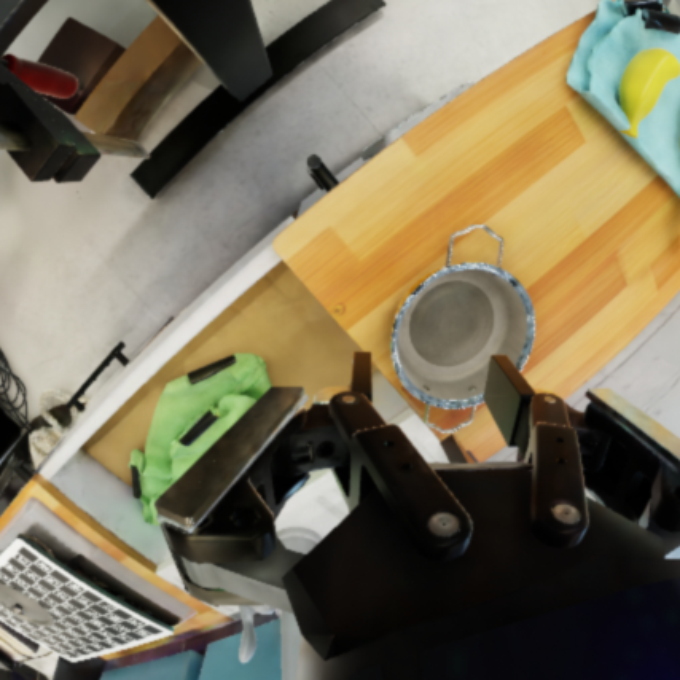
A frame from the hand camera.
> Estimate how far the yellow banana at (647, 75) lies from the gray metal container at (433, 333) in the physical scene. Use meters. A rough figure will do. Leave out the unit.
0.25
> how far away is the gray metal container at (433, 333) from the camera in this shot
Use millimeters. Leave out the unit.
274
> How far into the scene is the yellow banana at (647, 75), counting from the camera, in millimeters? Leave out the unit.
179
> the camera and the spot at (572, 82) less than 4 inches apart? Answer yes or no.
No.
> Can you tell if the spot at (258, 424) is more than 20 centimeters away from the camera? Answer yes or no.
No.
